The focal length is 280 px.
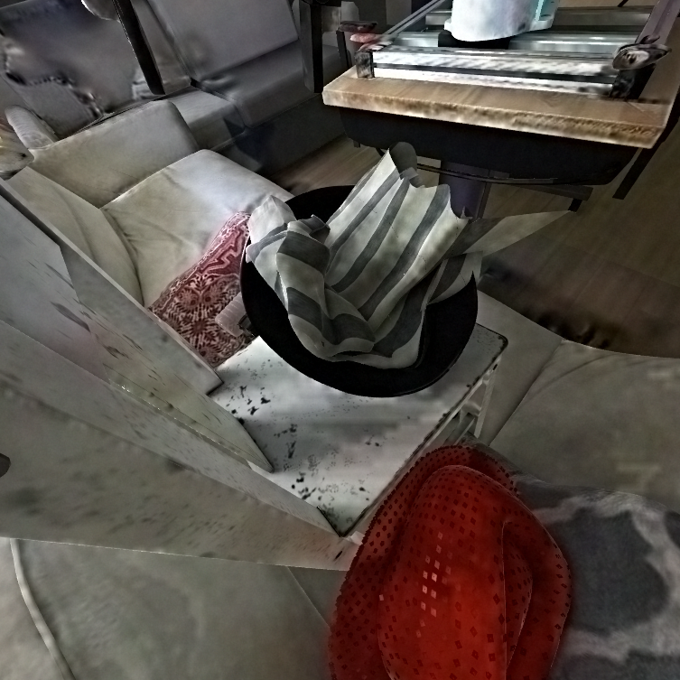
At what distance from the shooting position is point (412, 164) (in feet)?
1.11

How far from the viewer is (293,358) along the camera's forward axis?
0.23 metres

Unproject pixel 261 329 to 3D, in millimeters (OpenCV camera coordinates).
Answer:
(-59, -7, 244)

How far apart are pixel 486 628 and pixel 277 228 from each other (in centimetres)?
34.8

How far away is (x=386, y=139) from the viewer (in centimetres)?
64.3

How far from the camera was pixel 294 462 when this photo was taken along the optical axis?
10.94 inches

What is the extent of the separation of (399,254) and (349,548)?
28.2 cm

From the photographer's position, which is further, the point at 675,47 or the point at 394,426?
the point at 675,47

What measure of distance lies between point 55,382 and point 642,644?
1.184ft

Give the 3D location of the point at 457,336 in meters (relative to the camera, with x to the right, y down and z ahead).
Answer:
(0.104, -0.002, 0.225)

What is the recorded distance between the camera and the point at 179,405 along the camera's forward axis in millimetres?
197

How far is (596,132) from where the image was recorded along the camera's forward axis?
38.0 cm

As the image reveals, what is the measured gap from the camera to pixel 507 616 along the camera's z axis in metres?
0.19

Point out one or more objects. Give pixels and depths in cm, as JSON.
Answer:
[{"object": "striped towel", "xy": [373, 294], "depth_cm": 26.1}, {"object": "red cloth", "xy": [469, 587], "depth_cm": 19.1}]

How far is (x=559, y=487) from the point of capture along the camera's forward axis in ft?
0.92

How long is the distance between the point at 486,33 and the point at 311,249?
0.58 m

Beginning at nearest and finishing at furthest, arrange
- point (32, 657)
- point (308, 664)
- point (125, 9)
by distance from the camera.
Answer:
point (125, 9)
point (32, 657)
point (308, 664)

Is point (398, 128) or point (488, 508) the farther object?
point (398, 128)
